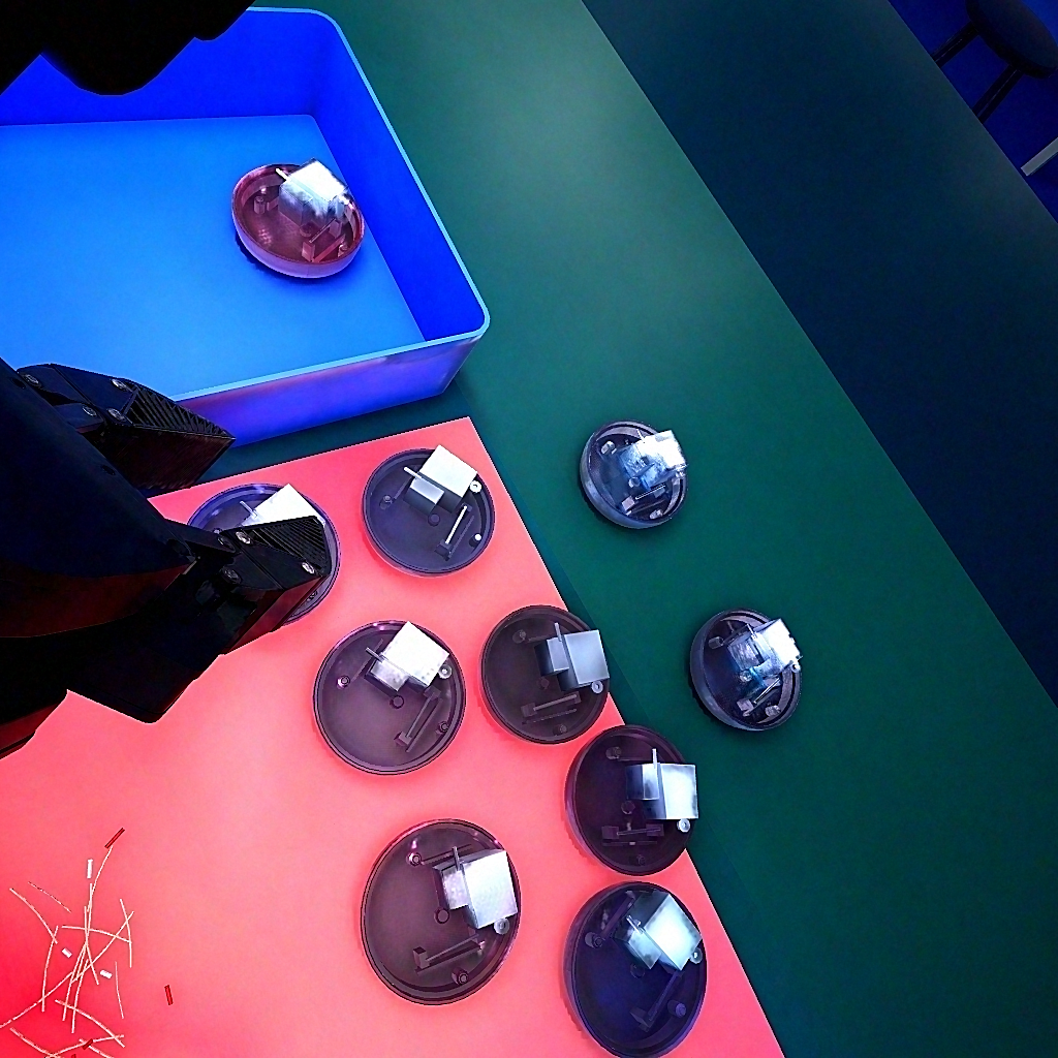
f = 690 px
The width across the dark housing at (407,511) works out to 2.6 inches.
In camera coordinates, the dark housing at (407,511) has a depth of 13.2 inches.
